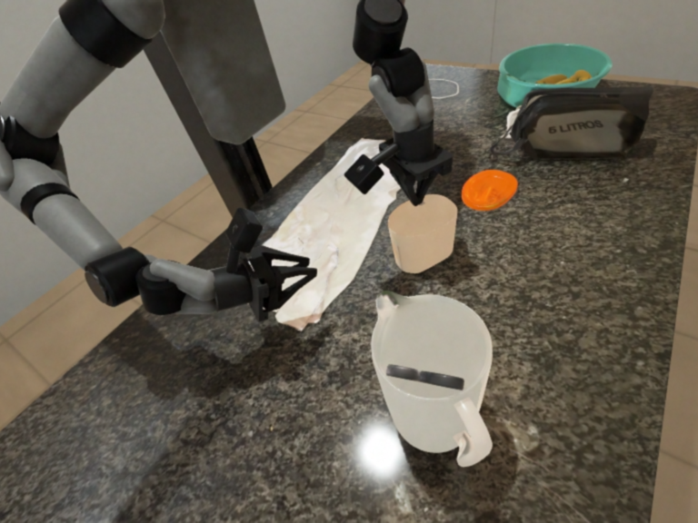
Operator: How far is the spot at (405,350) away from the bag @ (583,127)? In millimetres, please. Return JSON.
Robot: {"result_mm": 615}
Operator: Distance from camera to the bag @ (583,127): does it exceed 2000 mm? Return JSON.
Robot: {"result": false}
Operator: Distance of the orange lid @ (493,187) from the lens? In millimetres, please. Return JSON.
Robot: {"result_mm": 792}
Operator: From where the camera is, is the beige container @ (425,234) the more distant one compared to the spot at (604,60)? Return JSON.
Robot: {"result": false}
